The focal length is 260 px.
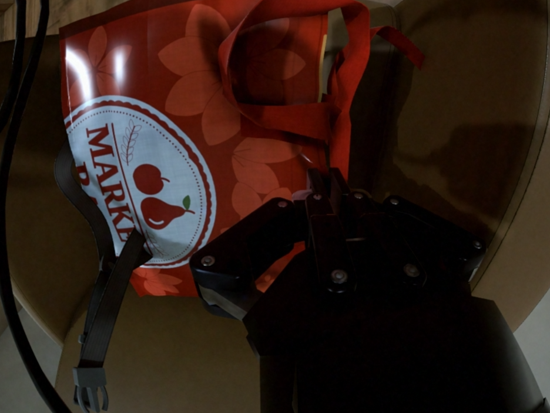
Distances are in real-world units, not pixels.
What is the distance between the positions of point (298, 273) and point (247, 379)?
1.194 ft

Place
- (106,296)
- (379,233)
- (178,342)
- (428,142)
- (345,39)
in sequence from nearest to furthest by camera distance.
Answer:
(379,233)
(106,296)
(428,142)
(345,39)
(178,342)

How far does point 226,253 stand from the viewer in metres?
0.09

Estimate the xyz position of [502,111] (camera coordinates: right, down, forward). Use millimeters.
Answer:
(110, -45, 83)

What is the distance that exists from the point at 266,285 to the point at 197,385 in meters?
0.25

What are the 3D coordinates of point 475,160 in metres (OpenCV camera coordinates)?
(0.112, -0.025, 0.112)

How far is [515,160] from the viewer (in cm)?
7.8

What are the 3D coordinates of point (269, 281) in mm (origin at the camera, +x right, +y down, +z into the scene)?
(-6, 73, 244)

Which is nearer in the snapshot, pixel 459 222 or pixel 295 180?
pixel 459 222

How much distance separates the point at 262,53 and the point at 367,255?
129 mm

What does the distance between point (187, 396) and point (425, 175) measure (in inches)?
17.48

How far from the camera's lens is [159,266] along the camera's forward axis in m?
0.23

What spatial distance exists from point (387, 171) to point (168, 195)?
245 mm

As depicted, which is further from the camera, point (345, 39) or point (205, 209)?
point (345, 39)

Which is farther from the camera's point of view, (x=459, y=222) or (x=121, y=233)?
(x=121, y=233)

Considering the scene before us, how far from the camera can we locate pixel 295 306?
7.3cm

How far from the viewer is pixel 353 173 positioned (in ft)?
1.09

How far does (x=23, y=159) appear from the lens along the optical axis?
27.7cm

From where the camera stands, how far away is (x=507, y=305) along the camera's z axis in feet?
0.36

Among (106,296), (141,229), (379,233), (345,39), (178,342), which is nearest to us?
(379,233)

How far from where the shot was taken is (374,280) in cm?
8.0

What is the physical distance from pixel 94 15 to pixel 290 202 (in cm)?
19.8

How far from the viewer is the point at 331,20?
9.35 inches
